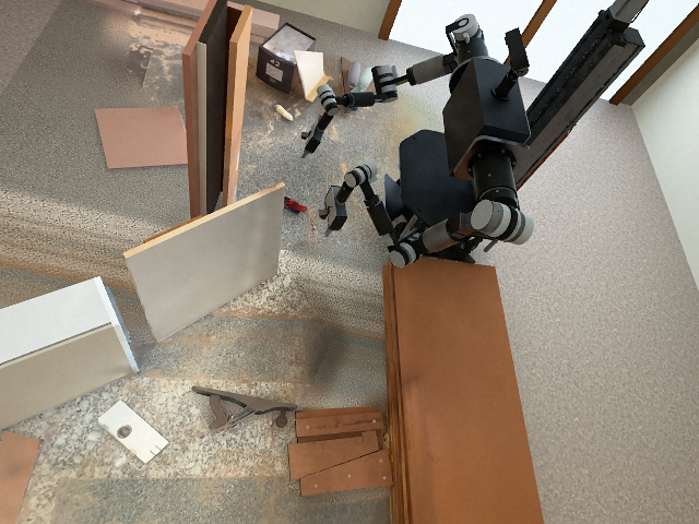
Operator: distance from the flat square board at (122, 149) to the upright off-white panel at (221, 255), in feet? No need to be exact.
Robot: 3 feet
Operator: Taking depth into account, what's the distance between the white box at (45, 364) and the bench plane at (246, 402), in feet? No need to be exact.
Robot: 2 feet
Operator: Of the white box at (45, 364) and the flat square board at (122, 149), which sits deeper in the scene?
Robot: the flat square board
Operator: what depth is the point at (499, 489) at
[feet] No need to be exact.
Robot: 5 feet
